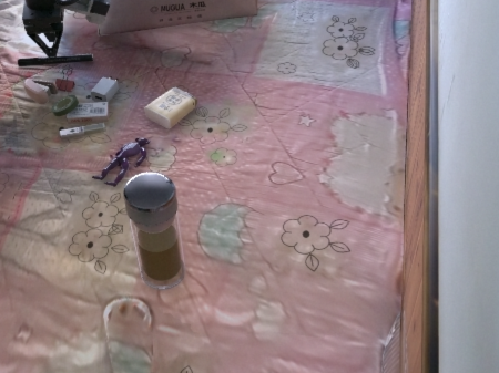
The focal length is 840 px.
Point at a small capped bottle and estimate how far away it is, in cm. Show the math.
Pixel: (159, 262)
Edge pixels: (136, 256), (182, 248)
Apparent size = √((182 - 136)² + (256 - 248)²) = 47 px
Actual size ≈ 6.3 cm
Distance = focal length × actual size / apparent size = 840 × 6.3 / 47 = 112.6 cm
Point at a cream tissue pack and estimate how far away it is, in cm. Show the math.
Pixel: (165, 109)
Edge pixels: (153, 121), (187, 92)
Apparent size = √((187 - 153)² + (121 - 92)²) = 45 px
Actual size ≈ 7.8 cm
Distance = focal length × actual size / apparent size = 840 × 7.8 / 45 = 145.6 cm
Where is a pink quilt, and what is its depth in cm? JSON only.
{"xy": [3, 297], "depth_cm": 117.1}
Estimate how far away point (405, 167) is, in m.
1.343
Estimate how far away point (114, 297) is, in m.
1.169
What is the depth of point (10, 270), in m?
1.205
